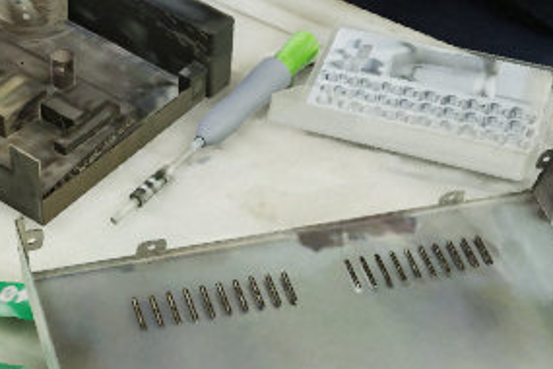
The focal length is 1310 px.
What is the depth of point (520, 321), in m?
0.561
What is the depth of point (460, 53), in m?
0.684
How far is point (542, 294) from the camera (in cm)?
57.4
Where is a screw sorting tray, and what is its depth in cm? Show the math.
Location: (451, 90)
Endpoints: (312, 70), (547, 127)
Size in pixels = √((547 − 312)² + (127 − 70)²) = 242 px
Physical size ≈ 12.4 cm
Depth = focal length × physical size / size in pixels = 1310 × 12.4 / 242 = 67.1 cm
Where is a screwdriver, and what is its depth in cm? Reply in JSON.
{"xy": [262, 84], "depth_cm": 65.7}
